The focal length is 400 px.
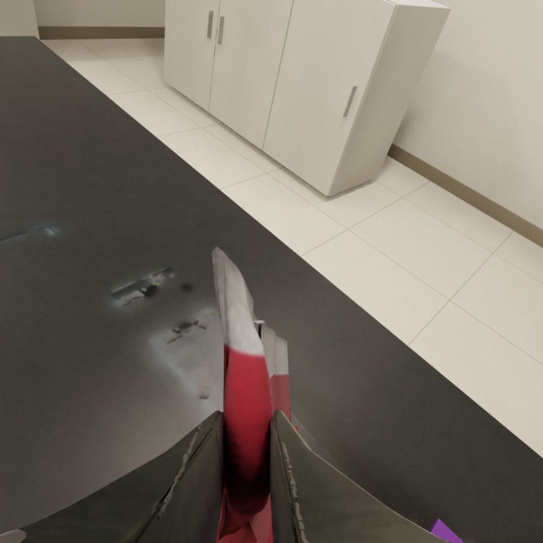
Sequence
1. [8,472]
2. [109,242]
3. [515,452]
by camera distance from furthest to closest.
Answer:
[109,242], [515,452], [8,472]

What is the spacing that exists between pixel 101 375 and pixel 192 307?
14.3 centimetres

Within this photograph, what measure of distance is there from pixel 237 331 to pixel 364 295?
166.3cm

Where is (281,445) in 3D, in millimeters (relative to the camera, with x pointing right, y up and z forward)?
(2, -33, 76)

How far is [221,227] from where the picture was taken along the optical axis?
67.3 cm

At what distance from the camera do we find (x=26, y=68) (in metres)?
0.952

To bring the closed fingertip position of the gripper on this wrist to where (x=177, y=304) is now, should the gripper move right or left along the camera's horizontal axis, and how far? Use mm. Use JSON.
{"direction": "left", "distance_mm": 120}

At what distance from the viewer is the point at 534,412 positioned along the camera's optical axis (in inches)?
57.61

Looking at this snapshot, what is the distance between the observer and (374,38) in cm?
167.0

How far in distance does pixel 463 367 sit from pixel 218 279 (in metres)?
1.660

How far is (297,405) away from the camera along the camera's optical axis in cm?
46.4

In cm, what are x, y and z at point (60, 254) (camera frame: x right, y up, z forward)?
(-29.4, 2.3, 55.4)

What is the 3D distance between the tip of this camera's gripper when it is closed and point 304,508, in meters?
0.061

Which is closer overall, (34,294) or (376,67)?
(34,294)

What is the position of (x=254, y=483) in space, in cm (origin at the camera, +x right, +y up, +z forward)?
(-0.4, -5.1, 9.7)

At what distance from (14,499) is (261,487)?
35.9 cm

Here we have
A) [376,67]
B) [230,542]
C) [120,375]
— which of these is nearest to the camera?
[230,542]

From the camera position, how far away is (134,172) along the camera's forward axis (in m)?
0.736

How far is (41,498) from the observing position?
0.348 m

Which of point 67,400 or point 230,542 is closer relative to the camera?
point 230,542

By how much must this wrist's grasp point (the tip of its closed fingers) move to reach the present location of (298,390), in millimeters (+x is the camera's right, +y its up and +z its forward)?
(39, -107, 370)

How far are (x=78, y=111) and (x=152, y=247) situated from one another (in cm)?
46.2

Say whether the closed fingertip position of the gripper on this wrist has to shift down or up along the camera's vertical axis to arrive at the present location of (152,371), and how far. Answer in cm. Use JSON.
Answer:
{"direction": "down", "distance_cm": 7.8}

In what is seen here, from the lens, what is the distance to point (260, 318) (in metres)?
0.546

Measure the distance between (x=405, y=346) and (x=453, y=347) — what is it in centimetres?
120.0

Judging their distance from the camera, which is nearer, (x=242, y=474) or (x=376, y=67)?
(x=242, y=474)

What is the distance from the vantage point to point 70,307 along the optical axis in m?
0.496
